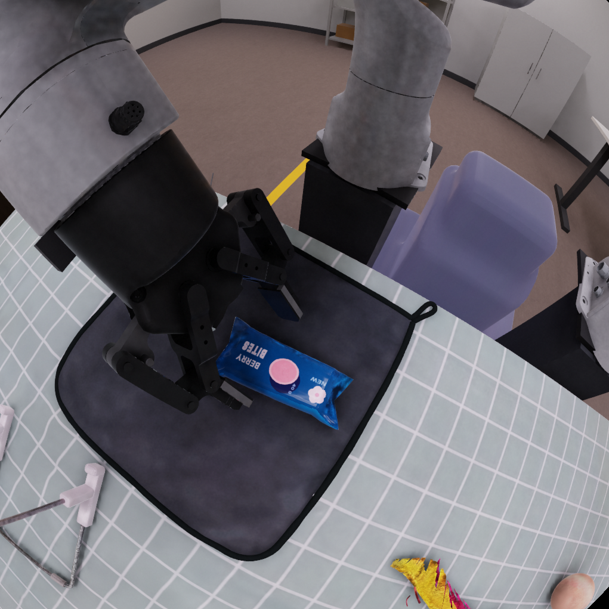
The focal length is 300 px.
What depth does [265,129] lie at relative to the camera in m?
1.601

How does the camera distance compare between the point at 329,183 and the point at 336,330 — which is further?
the point at 329,183

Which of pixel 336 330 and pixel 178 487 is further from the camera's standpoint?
pixel 336 330

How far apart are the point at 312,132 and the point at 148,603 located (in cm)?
198.6

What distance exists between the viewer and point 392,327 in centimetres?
29.6

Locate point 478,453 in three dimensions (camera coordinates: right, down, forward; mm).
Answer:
(181, 153, 248)

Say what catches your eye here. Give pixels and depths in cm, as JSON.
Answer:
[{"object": "blue snack packet", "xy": [283, 364], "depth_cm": 23.6}, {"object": "wire rack", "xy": [93, 483], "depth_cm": 18.9}]

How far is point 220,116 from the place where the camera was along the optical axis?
5.410 feet

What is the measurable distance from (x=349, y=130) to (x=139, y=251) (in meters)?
0.324

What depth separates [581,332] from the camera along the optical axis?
1.030ft

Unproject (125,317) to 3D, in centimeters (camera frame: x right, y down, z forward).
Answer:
(-18.5, 1.5, 27.3)

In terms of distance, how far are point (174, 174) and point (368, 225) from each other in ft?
1.179

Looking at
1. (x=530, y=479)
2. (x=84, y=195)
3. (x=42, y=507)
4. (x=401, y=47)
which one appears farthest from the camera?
(x=530, y=479)

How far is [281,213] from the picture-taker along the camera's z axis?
4.286 feet

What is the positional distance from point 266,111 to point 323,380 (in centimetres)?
201.2

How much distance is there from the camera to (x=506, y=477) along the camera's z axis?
23.7 cm

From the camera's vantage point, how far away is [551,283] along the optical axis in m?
1.326

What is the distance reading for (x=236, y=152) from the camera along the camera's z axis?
4.848 feet
